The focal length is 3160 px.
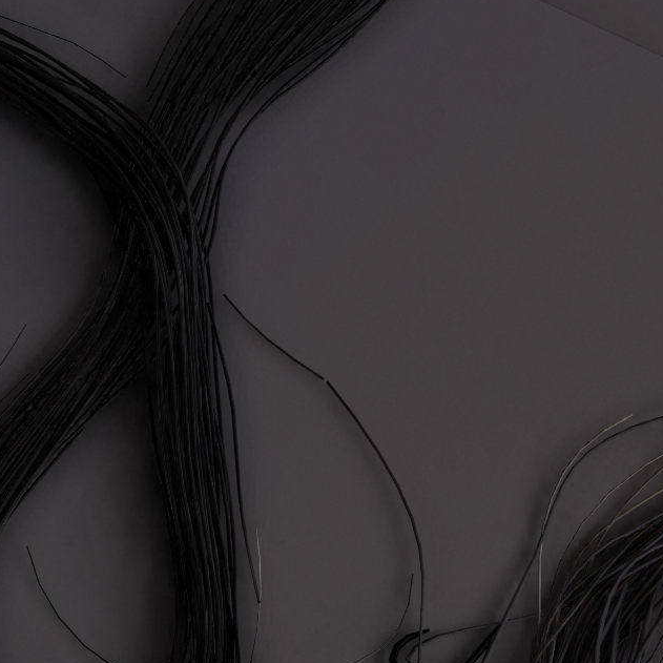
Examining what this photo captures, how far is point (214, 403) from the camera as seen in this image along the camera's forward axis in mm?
447

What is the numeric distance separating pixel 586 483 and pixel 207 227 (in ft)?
0.21

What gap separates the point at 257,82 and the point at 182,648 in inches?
3.33

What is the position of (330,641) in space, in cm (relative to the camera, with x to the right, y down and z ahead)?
(0.0, 4.3, 43.7)

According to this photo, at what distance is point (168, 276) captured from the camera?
44.2cm

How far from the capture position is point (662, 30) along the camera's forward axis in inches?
19.51

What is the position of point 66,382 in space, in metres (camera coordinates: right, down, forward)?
(-0.037, 0.007, 0.440)

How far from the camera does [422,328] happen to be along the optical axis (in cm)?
45.7

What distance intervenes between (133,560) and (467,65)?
0.09 meters

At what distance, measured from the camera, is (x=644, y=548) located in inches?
17.56

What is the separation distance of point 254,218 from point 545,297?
0.04 meters

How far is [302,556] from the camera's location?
0.44 meters

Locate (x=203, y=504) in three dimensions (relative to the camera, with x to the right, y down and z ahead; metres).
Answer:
(-0.018, 0.024, 0.434)

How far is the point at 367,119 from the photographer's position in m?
0.47

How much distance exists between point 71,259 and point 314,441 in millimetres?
43

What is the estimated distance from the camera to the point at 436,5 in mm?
477

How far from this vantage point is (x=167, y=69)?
1.512 feet
